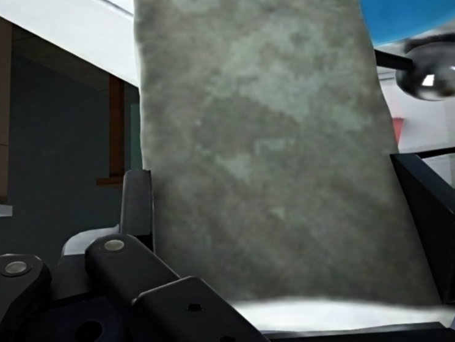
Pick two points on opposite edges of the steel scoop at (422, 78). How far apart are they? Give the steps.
Real size ≈ 3.7 cm
Edges: (419, 46), (425, 100)
Apparent size = √((425 − 419)² + (100 − 46)²) = 54 px
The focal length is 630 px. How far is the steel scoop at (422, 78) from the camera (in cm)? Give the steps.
Depth = focal length × real size ÷ apparent size = 630 × 3.7 ÷ 54 = 43.2 cm
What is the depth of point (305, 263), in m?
0.14
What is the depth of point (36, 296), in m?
0.11
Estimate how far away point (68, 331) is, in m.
0.12
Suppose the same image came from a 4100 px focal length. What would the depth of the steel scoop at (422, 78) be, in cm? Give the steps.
Depth = focal length × real size ÷ apparent size = 4100 × 3.7 ÷ 54 = 280.9 cm
